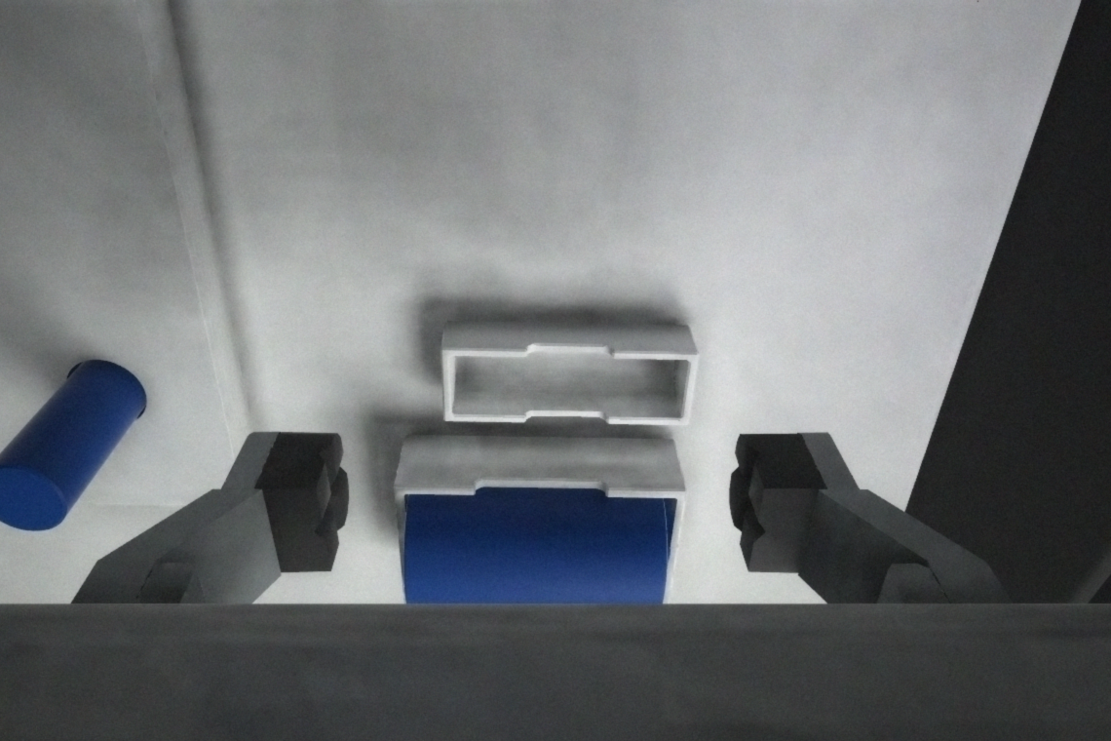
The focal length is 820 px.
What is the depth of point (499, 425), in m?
0.199
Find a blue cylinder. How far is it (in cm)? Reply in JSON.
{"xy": [30, 497], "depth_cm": 14.8}
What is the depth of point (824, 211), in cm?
17.0
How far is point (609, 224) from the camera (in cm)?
17.2
